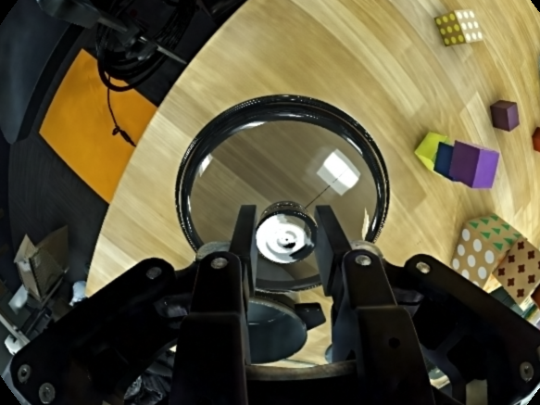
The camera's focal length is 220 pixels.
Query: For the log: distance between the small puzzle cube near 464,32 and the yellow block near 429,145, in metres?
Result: 0.108
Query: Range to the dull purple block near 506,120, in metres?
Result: 0.123
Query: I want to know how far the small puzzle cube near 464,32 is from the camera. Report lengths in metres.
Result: 0.091
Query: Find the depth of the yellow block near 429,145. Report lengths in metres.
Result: 0.151
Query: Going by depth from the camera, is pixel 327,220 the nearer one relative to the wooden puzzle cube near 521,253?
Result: yes
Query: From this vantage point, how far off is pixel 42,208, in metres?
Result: 1.047
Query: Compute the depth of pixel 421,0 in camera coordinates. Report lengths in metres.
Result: 0.105
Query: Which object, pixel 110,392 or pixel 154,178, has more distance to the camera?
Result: pixel 154,178
